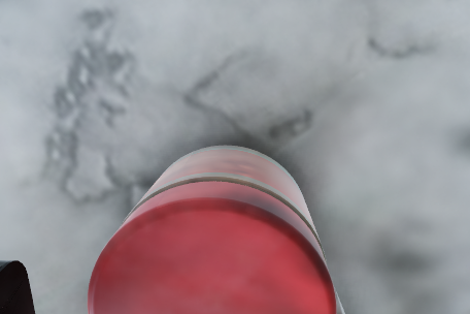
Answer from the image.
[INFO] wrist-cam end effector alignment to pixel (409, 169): Right: 39 mm; up: 10 mm
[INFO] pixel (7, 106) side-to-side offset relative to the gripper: Left: 72 mm
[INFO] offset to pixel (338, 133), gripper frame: Right: 18 mm; up: 21 mm; forward: 46 mm
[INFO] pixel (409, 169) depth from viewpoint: 123 mm
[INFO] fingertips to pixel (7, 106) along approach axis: 43 mm
